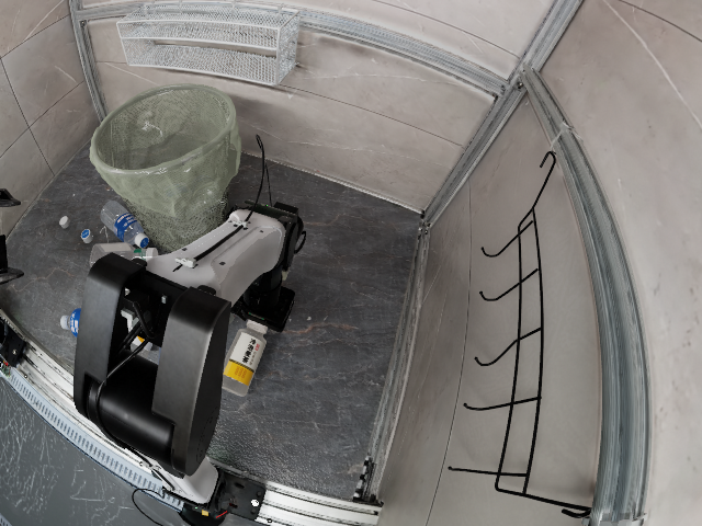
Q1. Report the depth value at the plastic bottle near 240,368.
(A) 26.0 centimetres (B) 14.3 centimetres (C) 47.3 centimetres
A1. C

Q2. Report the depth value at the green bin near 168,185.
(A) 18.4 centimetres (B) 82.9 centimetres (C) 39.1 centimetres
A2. C

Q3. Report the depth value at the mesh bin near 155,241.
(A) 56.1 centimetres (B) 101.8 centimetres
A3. A

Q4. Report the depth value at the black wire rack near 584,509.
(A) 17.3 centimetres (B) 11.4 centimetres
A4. B

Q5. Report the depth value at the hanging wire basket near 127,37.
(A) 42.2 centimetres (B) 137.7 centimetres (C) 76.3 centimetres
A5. A

